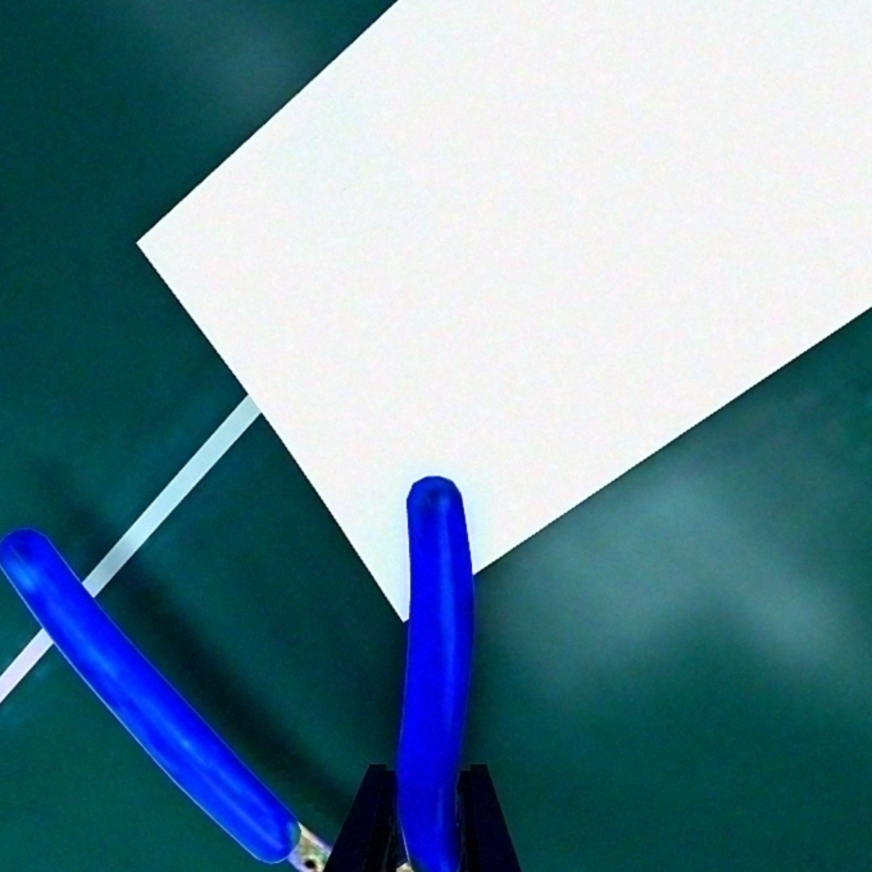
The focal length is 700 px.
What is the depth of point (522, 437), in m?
0.140
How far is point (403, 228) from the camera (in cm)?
13.0
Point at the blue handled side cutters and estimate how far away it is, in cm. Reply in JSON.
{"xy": [426, 739], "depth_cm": 13.8}
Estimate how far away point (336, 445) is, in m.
0.144
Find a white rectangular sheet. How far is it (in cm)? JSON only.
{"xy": [363, 141], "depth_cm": 12.5}
